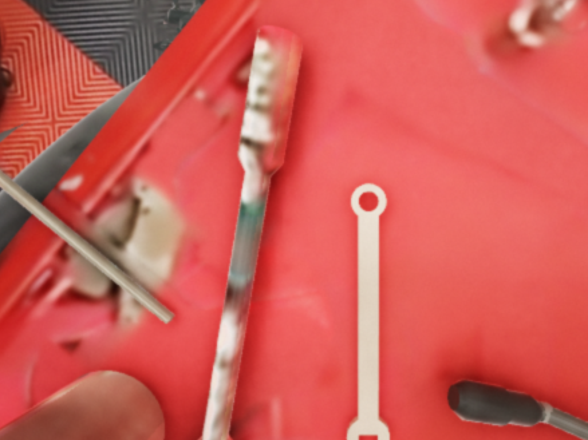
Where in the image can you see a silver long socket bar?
[281, 76]

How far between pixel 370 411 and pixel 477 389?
2.32 inches

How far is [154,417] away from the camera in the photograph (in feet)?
0.64

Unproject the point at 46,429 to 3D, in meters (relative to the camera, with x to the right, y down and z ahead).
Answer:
(-0.096, 0.088, 0.161)

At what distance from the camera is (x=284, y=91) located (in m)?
0.16

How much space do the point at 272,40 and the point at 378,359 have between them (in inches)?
6.76

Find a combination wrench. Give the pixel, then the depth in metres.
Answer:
(371, 293), 0.171 metres

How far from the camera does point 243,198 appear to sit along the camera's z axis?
0.17 metres

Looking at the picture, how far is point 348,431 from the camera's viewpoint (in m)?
0.18

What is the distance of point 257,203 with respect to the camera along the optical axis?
168 mm

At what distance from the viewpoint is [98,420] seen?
0.17 m

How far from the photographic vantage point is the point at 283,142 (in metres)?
0.17

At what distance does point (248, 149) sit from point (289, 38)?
57 mm

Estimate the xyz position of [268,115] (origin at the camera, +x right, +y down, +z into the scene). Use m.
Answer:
(-0.006, -0.050, 0.159)

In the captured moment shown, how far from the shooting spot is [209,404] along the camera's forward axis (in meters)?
0.18
